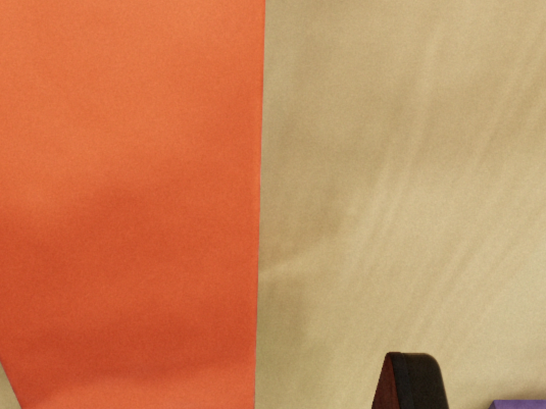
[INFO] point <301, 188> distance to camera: 19 centimetres.
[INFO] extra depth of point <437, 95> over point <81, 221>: 9 centimetres.
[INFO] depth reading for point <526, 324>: 24 centimetres.
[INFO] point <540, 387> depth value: 27 centimetres.
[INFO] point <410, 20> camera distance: 15 centimetres.
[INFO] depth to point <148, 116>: 7 centimetres.
